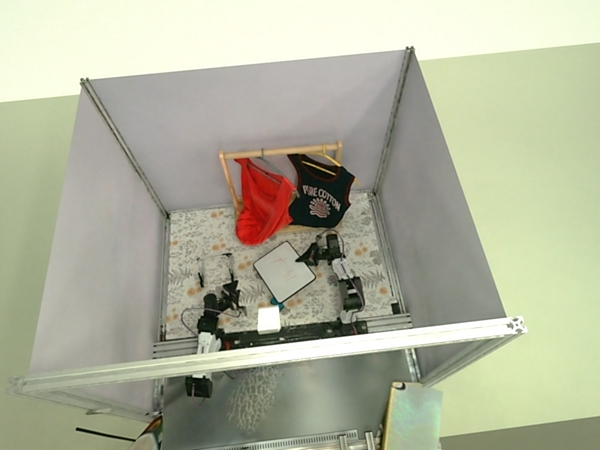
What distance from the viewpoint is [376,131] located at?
2.029m

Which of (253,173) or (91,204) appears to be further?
(253,173)

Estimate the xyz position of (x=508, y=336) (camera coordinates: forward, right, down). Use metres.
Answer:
(1.083, 0.524, 0.280)

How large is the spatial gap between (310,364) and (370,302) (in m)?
0.422

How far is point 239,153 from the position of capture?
6.108ft

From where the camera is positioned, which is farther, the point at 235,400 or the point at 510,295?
the point at 510,295

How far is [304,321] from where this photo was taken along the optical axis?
2.093 m

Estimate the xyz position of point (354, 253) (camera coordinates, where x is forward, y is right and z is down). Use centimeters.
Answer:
(226.1, 28.7, 14.9)

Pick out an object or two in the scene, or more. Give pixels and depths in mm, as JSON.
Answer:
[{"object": "wooden clothes rack", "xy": [237, 205], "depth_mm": 2219}, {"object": "whiteboard", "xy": [284, 268], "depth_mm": 2048}]

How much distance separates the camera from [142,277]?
6.585 ft

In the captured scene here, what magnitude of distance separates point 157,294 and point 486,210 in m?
2.419

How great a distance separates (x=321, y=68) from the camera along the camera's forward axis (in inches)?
65.49

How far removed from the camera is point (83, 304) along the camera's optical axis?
1415mm

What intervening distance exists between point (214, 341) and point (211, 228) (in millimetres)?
680

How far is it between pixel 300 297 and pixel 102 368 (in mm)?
1208

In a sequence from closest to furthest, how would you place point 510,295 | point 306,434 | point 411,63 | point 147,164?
1. point 411,63
2. point 306,434
3. point 147,164
4. point 510,295

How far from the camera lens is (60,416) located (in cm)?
261.6

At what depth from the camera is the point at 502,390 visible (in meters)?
2.634
